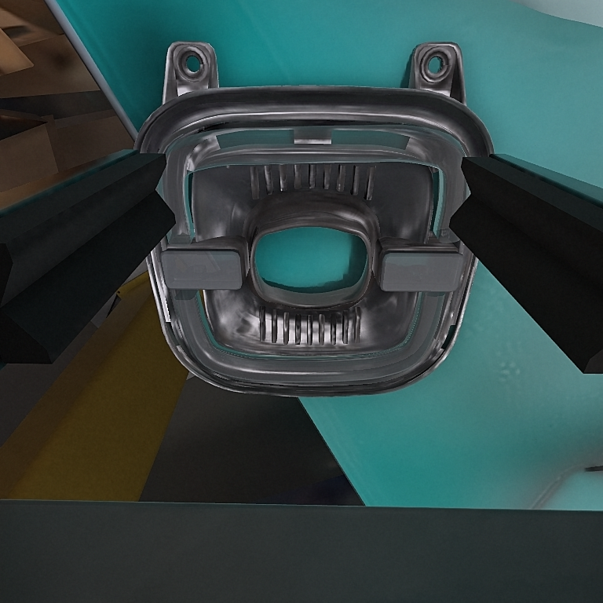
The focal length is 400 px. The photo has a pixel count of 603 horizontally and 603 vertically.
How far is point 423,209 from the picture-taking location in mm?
141

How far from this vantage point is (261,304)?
16.8 centimetres

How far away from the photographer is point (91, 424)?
1.787 ft

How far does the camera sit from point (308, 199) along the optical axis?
14.6 cm

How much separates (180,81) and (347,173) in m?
0.06

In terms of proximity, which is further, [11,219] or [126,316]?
[126,316]

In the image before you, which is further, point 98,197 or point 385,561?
point 98,197

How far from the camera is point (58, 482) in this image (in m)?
0.47

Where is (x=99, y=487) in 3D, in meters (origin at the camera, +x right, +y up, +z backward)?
(-0.261, -0.241, -0.513)

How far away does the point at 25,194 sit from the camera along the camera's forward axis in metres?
0.07

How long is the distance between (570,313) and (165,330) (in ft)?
0.47

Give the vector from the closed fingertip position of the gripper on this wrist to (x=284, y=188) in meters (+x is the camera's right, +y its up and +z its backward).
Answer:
(-0.009, 0.001, -0.012)

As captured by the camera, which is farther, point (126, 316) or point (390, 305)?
point (126, 316)

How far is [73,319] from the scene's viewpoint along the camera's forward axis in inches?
2.65

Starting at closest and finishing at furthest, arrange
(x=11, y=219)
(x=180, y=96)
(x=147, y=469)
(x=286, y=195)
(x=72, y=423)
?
(x=11, y=219)
(x=180, y=96)
(x=286, y=195)
(x=72, y=423)
(x=147, y=469)

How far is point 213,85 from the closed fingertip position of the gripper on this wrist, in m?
0.04

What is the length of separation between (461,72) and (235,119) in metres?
0.07

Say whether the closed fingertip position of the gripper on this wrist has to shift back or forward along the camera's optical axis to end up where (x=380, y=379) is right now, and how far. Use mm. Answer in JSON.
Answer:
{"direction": "forward", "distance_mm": 42}

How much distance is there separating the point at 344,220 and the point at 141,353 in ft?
2.09

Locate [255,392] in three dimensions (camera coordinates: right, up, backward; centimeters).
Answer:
(-2.0, -4.0, -17.3)

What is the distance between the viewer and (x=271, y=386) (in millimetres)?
174

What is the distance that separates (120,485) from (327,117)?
1.912 feet

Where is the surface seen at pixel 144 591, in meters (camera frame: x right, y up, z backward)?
(-0.007, -0.012, -0.016)

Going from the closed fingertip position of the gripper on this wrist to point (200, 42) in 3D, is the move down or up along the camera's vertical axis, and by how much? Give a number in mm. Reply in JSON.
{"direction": "up", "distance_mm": 44}

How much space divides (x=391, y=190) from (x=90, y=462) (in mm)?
546

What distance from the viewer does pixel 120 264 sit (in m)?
0.09

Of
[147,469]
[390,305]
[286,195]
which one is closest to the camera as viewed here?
[286,195]
